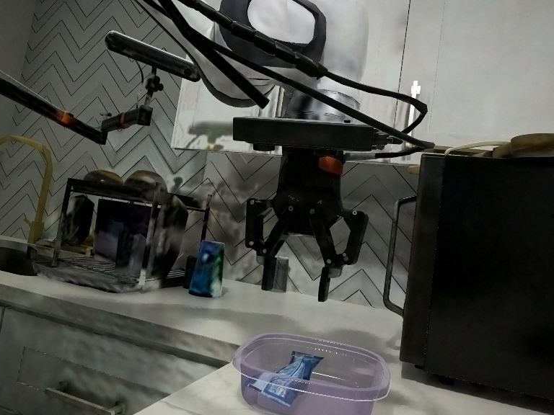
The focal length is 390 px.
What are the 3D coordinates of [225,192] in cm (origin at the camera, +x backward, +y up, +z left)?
(-138.7, 5.5, 18.2)

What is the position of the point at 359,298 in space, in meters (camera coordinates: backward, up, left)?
(-1.167, -0.279, -0.254)

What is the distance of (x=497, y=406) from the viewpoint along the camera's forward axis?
1.571ft

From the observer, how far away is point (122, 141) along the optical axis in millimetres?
1592

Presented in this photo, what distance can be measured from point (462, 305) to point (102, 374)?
2.038 feet

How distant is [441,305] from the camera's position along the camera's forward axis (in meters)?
0.52

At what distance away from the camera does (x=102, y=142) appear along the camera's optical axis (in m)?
0.95

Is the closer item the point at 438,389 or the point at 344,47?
the point at 344,47

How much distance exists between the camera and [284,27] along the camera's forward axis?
1.237 feet

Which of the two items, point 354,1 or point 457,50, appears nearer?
point 354,1

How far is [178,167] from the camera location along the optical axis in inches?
58.09

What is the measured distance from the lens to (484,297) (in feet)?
1.64

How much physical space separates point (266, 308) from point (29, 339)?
1.569ft

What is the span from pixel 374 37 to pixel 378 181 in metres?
0.43

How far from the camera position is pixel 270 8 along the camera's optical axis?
0.37 m

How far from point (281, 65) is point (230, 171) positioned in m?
1.01

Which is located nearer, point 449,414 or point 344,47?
point 344,47
